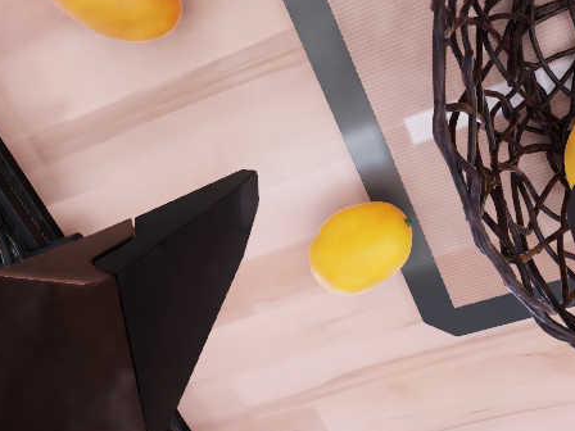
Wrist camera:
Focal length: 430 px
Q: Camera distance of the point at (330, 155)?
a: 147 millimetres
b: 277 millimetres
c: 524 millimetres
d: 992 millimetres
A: b: 277 millimetres
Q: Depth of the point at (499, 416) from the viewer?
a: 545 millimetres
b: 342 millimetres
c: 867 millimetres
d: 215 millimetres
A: b: 342 millimetres
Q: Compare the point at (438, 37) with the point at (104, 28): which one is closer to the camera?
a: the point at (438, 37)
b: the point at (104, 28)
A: a: the point at (438, 37)
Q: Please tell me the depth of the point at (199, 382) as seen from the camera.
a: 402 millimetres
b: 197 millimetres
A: a: 402 millimetres
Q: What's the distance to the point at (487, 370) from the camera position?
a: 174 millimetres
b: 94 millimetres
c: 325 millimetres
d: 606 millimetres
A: c: 325 millimetres
